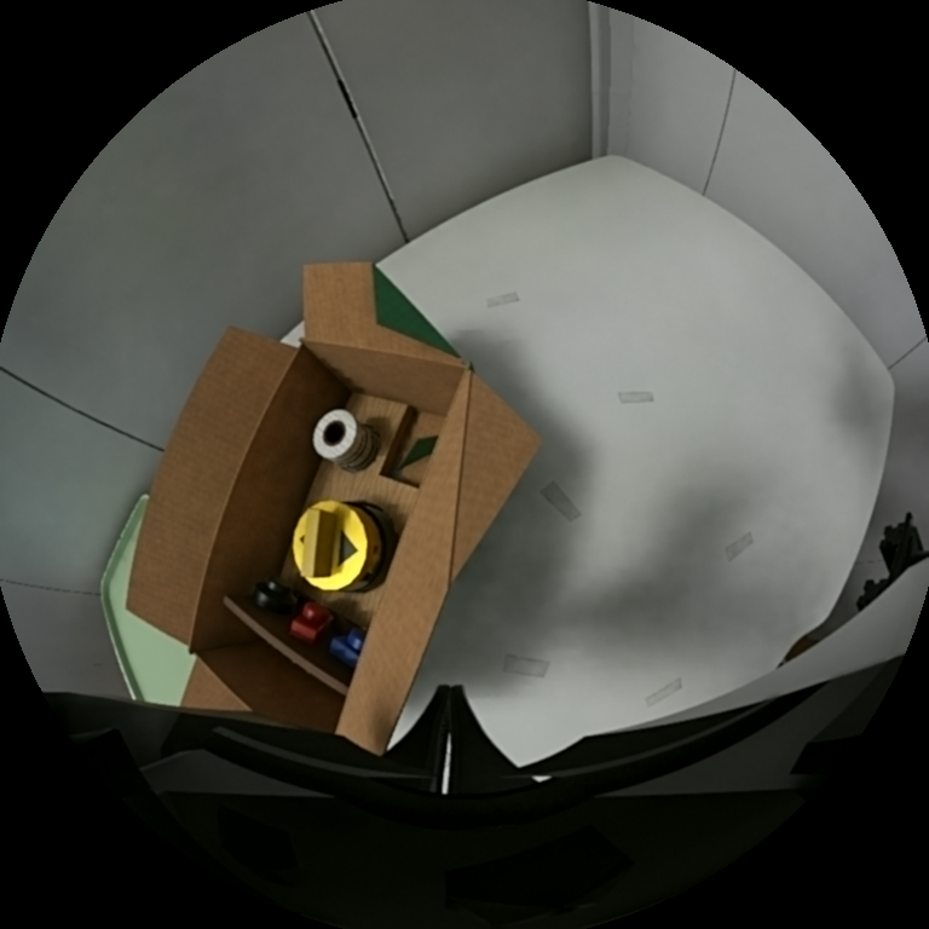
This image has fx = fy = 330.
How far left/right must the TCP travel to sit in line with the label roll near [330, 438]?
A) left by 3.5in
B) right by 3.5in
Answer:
A
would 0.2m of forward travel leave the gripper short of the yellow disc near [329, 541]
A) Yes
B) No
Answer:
B
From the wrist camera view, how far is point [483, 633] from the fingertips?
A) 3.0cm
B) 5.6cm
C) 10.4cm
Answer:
C
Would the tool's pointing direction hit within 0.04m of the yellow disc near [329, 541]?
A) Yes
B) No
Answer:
B
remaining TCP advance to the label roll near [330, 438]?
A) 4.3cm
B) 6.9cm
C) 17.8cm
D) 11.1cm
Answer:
D
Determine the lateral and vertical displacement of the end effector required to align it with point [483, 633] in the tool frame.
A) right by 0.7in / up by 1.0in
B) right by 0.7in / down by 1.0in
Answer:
B
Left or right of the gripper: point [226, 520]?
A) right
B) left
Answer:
B
